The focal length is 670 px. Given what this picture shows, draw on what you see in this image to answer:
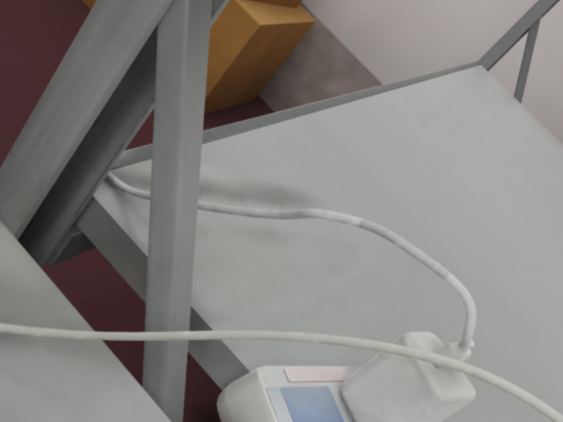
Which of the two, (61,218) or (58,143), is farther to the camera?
(61,218)

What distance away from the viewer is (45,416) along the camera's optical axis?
25.5 cm

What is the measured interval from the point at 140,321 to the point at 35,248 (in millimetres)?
995

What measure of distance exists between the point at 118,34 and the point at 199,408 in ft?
3.691

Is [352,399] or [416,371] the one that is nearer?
[416,371]

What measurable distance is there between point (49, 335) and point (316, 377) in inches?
5.11

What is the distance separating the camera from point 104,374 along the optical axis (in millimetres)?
285

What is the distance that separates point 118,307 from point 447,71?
2.514 ft

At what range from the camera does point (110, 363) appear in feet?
0.953

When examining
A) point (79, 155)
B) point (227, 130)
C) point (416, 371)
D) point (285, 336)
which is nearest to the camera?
point (285, 336)

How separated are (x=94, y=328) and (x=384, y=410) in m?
1.045

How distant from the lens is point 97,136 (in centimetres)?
33.7

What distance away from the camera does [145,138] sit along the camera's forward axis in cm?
178.3

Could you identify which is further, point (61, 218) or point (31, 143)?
point (61, 218)

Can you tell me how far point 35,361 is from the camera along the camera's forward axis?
0.268 meters

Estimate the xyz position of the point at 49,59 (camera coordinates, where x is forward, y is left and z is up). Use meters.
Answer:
(1.751, 0.611, 0.399)

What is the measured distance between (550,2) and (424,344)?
110.2 centimetres

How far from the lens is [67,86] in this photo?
0.911ft

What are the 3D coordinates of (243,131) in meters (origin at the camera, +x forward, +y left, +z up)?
(0.513, 0.029, 0.061)

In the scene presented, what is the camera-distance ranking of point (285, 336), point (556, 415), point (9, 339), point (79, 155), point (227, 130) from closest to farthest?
point (556, 415), point (285, 336), point (9, 339), point (79, 155), point (227, 130)

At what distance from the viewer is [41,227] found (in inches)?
14.63

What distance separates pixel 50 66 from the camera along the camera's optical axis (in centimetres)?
173.2

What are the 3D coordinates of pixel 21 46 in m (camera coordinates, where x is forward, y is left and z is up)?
(1.713, 0.669, 0.424)
